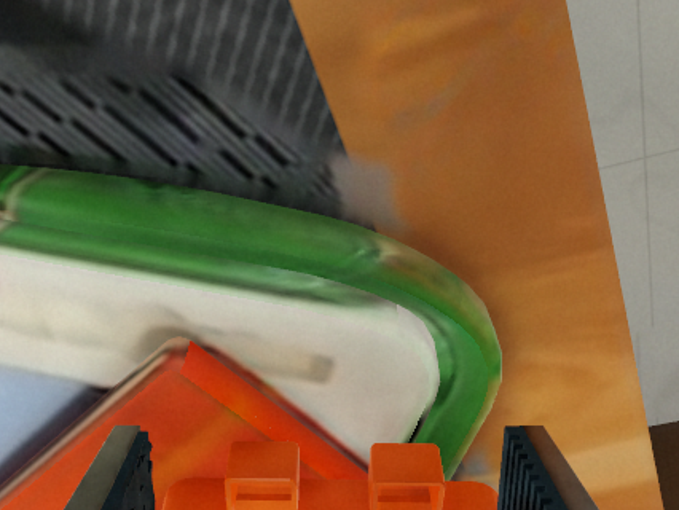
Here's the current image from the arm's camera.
For this image, determine the depth of point (118, 246). Answer in millimeters. Answer: 182 millimeters
Depth of point (311, 470) from the viewer (millimeters)? Answer: 193 millimeters
Give me the range from the camera to point (163, 466). Answer in millimeters. Answer: 192 millimeters
Tell me the distance from the viewpoint to point (35, 340). Answer in millimeters. Answer: 186 millimeters
the depth at point (168, 271) (millimeters)? Answer: 177 millimeters
